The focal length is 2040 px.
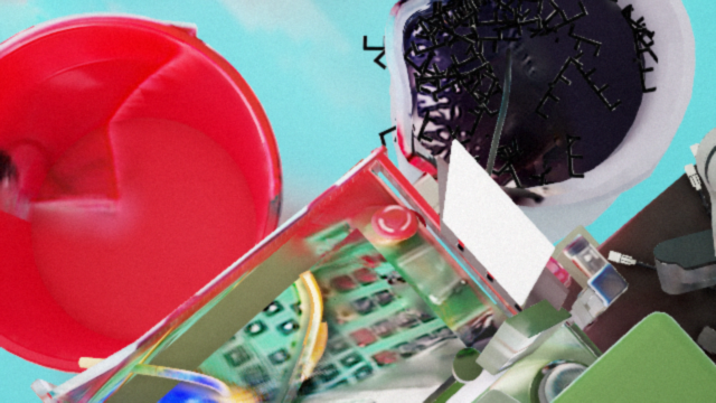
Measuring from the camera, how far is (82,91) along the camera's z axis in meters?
2.596

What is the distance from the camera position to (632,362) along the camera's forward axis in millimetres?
835

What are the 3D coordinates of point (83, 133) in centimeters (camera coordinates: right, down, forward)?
(-36.6, -9.0, 272.0)

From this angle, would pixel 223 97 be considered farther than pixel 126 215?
No

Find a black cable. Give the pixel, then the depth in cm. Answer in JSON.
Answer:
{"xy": [613, 256], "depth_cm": 186.1}

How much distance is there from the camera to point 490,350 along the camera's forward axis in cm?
151.7

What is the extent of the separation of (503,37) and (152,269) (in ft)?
2.371

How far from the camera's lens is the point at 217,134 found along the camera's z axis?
2681 millimetres

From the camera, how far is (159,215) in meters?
2.715

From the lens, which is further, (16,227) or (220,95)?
(16,227)

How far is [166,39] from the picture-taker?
2412mm

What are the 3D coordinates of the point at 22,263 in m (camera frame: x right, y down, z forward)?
(-0.435, 0.081, 2.650)

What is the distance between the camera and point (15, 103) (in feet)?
8.250

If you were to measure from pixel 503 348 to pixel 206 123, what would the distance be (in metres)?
1.279

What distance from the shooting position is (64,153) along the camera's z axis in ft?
8.942

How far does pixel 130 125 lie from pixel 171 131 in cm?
5.6

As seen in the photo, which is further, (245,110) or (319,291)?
(245,110)

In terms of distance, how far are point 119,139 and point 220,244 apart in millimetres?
198

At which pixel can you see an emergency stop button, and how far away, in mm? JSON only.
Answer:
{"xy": [391, 215], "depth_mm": 1905}
